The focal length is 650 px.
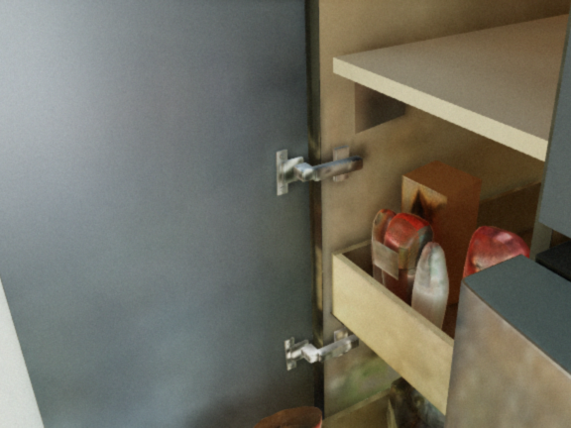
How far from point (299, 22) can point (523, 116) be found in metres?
0.306

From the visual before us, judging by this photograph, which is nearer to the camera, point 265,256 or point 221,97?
point 221,97

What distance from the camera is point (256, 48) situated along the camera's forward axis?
766 millimetres

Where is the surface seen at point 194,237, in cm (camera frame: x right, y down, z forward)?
(-11.4, 2.9, 83.1)

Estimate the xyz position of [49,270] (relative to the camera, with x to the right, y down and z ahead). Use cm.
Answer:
(-26.8, 6.5, 75.4)

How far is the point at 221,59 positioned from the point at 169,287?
0.296 metres

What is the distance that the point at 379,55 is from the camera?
0.801m

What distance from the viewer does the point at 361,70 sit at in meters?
0.757

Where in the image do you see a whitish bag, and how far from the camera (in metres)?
(434, 286), 0.799 metres

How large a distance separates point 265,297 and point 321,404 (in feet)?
0.839

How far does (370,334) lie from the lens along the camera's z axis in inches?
34.75

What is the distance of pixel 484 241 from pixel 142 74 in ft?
1.421

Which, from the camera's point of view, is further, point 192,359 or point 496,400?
point 192,359

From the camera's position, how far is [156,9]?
0.693 metres

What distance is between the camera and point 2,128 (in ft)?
2.192

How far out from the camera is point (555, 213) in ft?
1.656

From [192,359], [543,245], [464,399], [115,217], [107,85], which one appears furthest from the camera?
[192,359]

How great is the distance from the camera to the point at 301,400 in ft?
3.462
